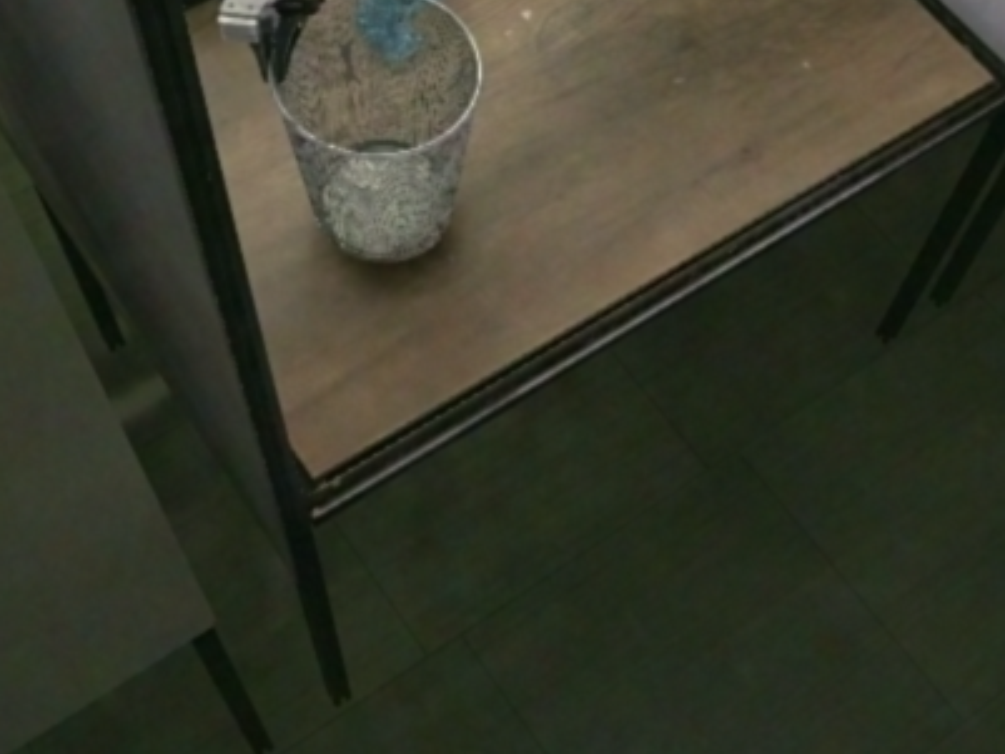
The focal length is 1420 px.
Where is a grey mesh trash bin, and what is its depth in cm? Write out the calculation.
Pixel: (357, 186)
Edge pixels: (293, 153), (483, 85)
Apparent span = √((483 - 293)² + (153 - 85)²) = 202 px
Real span ≈ 22.8 cm
Depth = focal length · real span / apparent span = 1420 · 22.8 / 202 = 160.3 cm
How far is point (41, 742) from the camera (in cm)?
226.5
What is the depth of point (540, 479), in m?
2.52
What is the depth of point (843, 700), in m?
2.37
